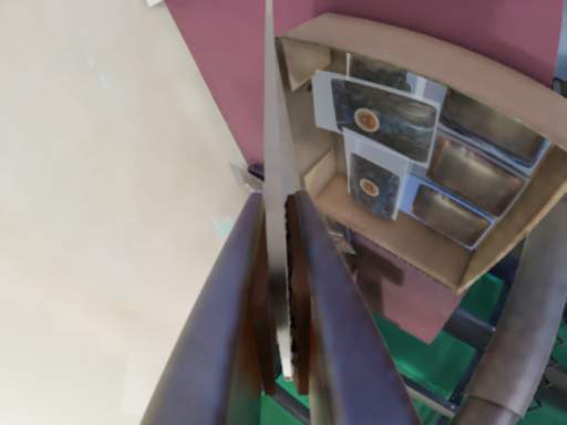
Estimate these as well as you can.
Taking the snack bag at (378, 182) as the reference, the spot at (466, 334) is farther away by 0.716 m.
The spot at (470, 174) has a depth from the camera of 0.300 m.
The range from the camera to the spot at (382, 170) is 0.381 m.
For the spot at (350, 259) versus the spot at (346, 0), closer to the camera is the spot at (346, 0).
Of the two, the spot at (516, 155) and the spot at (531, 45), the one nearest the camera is the spot at (531, 45).
